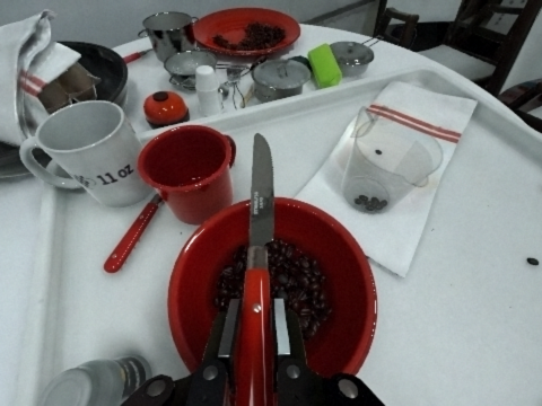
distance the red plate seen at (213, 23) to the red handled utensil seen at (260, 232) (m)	0.657
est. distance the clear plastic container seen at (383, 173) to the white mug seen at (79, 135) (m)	0.331
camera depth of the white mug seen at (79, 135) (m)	0.261
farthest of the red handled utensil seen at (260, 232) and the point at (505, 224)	point at (505, 224)
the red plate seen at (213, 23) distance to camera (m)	0.581
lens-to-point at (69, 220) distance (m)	0.266
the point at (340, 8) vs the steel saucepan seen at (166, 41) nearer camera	steel saucepan seen at (166, 41)
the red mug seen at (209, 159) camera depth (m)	0.286
